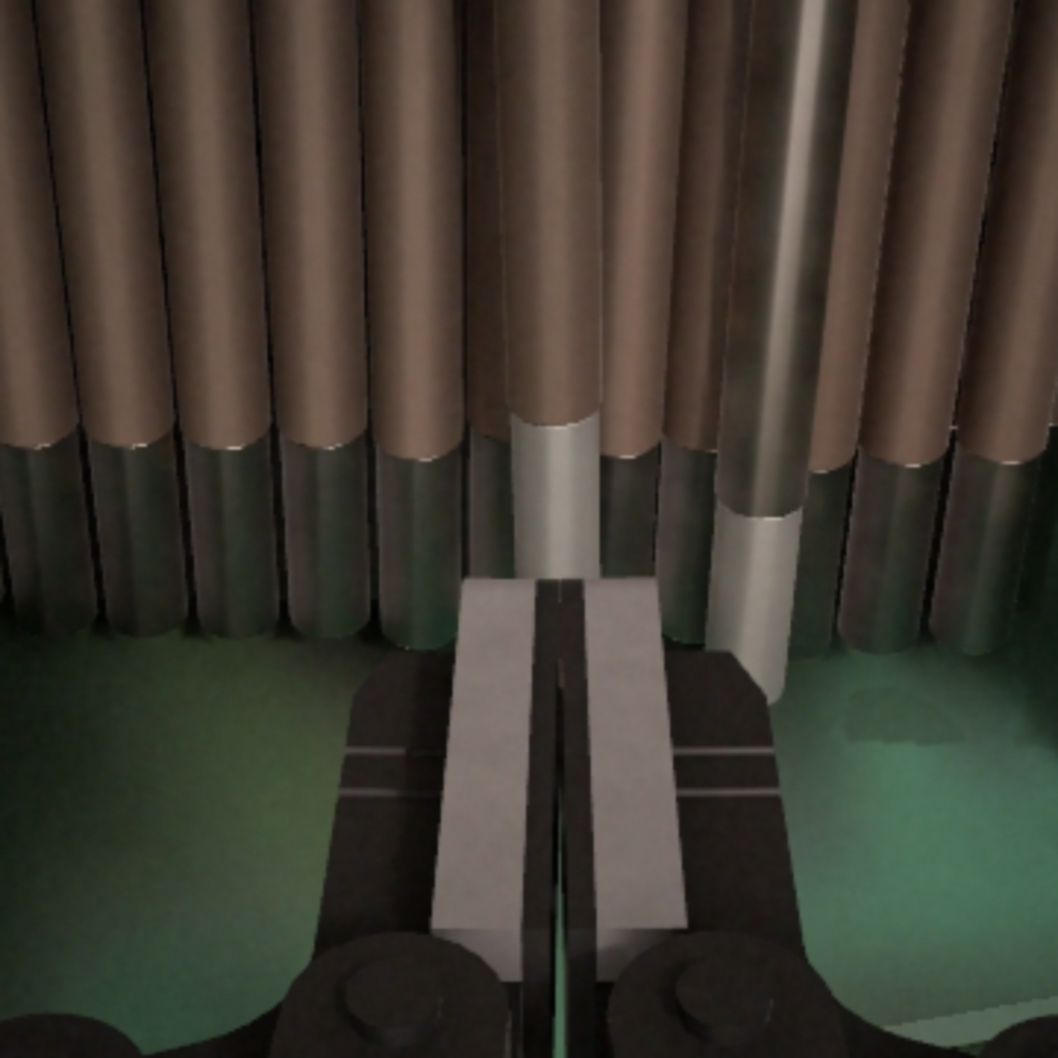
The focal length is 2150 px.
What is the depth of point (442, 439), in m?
0.294
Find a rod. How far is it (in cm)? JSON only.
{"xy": [404, 104], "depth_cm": 26.6}
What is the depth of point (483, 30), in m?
0.262
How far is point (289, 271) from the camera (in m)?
0.280
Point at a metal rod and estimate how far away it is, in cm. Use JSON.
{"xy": [530, 213], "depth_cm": 26.3}
